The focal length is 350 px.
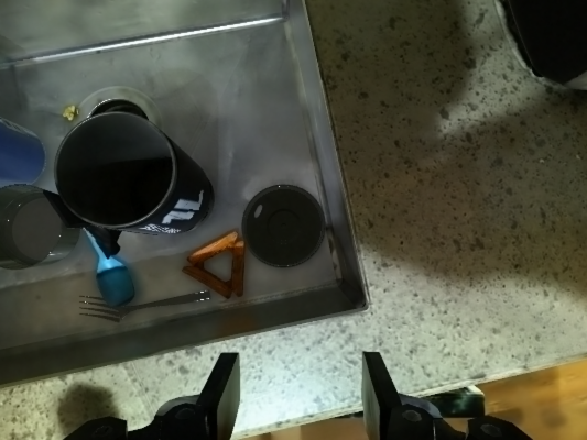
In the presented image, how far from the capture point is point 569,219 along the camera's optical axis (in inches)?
12.79

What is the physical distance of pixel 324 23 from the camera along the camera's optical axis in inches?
13.36

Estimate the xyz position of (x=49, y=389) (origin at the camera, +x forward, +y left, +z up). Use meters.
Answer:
(0.316, 0.213, -0.149)

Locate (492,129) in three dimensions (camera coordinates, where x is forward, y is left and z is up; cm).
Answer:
(33.1, -19.3, 8.8)

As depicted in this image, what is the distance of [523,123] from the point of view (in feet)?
1.09

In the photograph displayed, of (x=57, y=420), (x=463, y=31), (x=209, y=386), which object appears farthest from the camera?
(x=463, y=31)

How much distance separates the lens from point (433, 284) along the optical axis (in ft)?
1.05

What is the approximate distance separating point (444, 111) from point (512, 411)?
124.3 cm

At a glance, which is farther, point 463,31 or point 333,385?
point 463,31

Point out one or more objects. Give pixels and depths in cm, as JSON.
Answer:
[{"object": "black round lid", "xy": [303, 223], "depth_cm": 47.9}, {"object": "black container", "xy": [131, 174], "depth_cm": 43.6}, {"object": "brown triangular stand", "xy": [234, 245], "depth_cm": 46.9}, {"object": "dark grey container", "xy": [34, 227], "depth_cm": 46.7}, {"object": "blue spoon", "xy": [118, 287], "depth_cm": 47.2}, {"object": "grey fork", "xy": [177, 299], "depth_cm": 46.6}]

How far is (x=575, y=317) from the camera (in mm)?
318

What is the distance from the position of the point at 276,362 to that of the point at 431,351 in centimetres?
14.2

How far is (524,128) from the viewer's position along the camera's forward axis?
331 millimetres

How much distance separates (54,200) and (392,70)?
1.069ft

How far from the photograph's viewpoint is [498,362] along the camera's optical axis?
1.035ft

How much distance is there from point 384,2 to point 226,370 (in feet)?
1.19

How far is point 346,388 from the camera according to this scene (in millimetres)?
314

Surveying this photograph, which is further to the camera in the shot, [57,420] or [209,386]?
[57,420]
